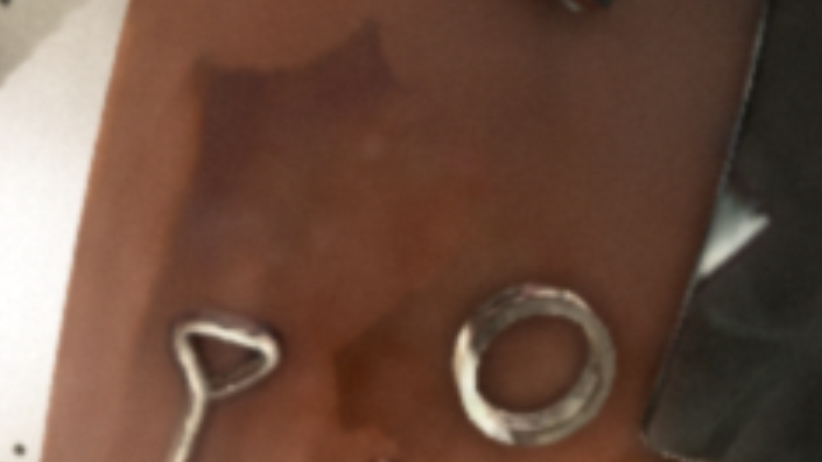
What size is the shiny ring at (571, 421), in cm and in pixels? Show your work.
Real size ≈ 4.4 cm
Edge pixels: (462, 400), (604, 329)
Apparent size = √((604 − 462)² + (400 − 329)²) = 159 px
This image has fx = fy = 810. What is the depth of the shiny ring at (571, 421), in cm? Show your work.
Depth = focal length × real size / apparent size = 810 × 4.4 / 159 = 22.4 cm
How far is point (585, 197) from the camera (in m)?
0.210
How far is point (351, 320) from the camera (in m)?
0.224
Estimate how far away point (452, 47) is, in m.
0.196
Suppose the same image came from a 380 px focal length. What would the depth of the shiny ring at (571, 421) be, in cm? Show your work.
Depth = focal length × real size / apparent size = 380 × 4.4 / 159 = 10.5 cm
